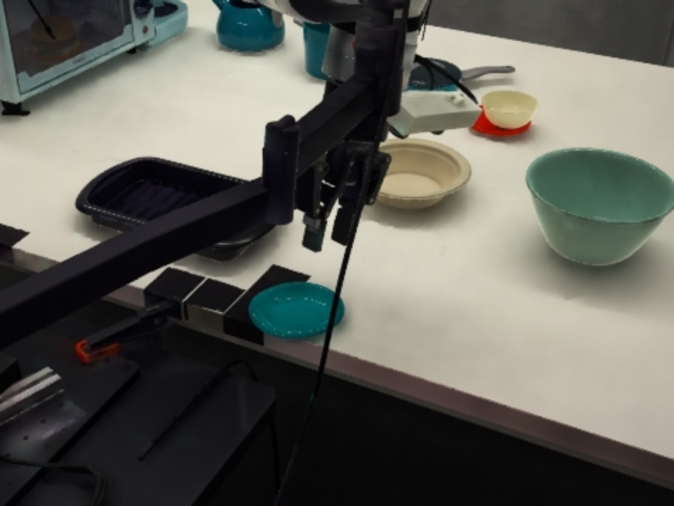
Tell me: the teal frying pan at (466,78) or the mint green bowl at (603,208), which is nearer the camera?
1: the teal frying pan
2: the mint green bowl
2: the mint green bowl
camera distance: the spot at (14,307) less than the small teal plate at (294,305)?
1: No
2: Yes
2: Yes
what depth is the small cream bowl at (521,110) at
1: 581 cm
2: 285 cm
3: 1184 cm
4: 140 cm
4: 140 cm
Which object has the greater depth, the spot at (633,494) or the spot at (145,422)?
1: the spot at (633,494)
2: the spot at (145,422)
1: the spot at (633,494)
